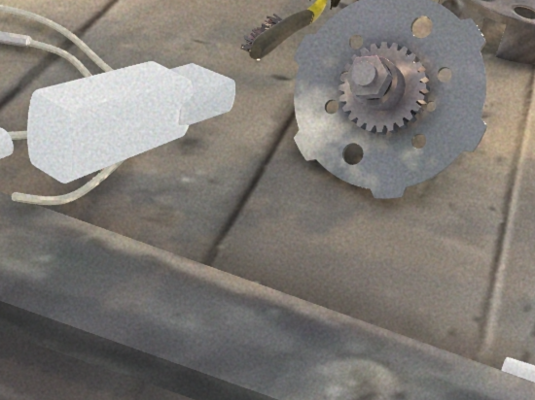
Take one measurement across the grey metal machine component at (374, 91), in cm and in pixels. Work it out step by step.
True span ≈ 10.2 cm
Endpoints: (294, 91), (486, 91)
Span in the image = 486 - 294 = 192 px
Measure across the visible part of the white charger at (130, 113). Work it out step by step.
True span ≈ 4.0 cm
Endpoints: (119, 69), (140, 153)
Span in the image = sqrt((140 - 119)^2 + (153 - 69)^2) = 87 px
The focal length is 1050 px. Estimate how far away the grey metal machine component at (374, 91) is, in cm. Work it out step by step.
Depth = focal length * true span / span in the image = 1050 * 10.2 / 192 = 55.8 cm
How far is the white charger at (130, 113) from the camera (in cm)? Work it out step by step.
Depth = focal length * true span / span in the image = 1050 * 4.0 / 87 = 48.3 cm
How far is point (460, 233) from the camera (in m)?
0.542
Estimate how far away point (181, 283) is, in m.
0.441
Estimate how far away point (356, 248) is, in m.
0.513
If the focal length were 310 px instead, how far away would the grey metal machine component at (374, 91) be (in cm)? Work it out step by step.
Depth = focal length * true span / span in the image = 310 * 10.2 / 192 = 16.5 cm
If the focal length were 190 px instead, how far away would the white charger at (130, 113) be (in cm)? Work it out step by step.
Depth = focal length * true span / span in the image = 190 * 4.0 / 87 = 8.7 cm
